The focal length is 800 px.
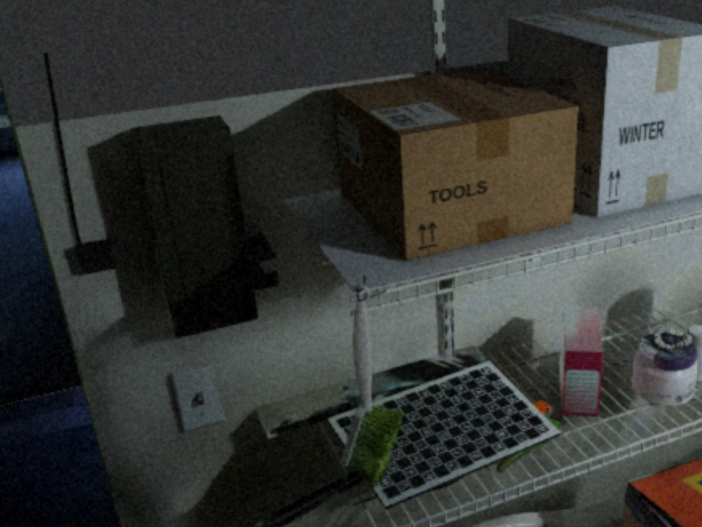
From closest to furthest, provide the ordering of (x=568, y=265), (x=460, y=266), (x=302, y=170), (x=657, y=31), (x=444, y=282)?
(x=460, y=266)
(x=657, y=31)
(x=302, y=170)
(x=444, y=282)
(x=568, y=265)

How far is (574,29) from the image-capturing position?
1.098m

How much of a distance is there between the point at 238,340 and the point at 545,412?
518 mm

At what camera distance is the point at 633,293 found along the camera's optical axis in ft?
5.155

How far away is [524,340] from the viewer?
1521 millimetres

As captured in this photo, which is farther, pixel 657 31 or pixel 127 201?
pixel 127 201

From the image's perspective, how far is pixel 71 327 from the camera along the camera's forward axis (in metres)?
1.212

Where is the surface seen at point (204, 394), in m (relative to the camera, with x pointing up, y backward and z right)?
(-0.212, -1.324, -0.235)

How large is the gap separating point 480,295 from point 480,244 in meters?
0.411

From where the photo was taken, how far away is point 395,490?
1.119 metres

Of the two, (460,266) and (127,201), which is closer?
(460,266)

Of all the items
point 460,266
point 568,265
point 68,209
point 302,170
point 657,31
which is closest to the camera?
point 460,266

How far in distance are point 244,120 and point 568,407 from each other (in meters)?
0.691

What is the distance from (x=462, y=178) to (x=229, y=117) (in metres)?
0.369

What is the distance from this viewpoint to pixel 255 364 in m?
1.341

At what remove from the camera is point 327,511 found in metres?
1.525

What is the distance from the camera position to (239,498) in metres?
1.442

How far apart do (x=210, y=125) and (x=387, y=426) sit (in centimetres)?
47.0

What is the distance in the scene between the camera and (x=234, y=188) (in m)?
1.133

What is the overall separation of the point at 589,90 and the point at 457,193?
0.238 m

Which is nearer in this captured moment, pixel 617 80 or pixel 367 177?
pixel 617 80

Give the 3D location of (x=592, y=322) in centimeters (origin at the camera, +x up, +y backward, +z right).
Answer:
(-10.1, -132.3, 40.9)

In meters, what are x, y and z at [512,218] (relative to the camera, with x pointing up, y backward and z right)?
(0.059, -1.040, 0.213)
